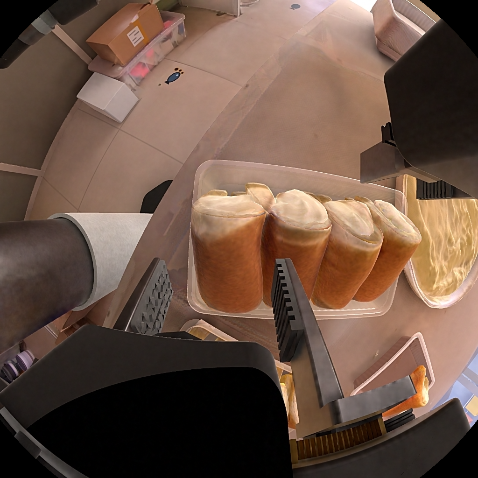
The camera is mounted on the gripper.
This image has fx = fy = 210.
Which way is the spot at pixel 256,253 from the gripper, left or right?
To grasp the spot at pixel 256,253, the jaws have to slide right.
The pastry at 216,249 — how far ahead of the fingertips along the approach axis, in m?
Along where the gripper points, the separation between its tips and the pastry at 216,249 is 0.03m.
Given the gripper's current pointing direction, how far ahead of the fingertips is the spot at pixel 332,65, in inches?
The along-axis distance from the fingertips to the spot at pixel 332,65 works out to 7in.
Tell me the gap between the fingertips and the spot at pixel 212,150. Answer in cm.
From the fingertips, the distance to the spot at pixel 212,150 comes to 14cm.
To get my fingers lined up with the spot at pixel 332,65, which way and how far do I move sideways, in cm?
The left/right displacement of the spot at pixel 332,65 relative to the tool tip is 12cm to the right.
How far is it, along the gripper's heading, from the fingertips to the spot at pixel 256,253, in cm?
The along-axis distance from the fingertips to the spot at pixel 256,253 works out to 4cm.
